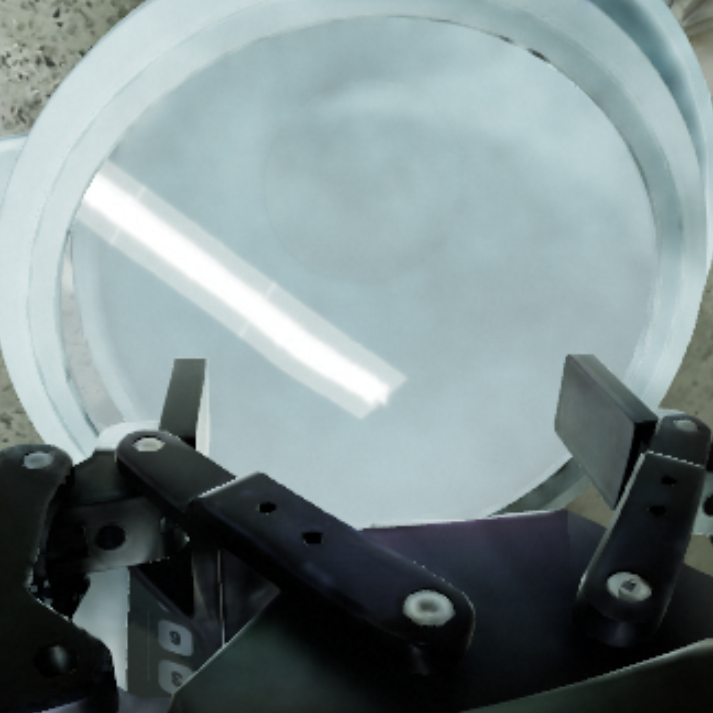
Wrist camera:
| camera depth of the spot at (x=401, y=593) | 8 centimeters |
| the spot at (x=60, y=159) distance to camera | 13 centimeters |
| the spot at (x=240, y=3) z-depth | 12 centimeters |
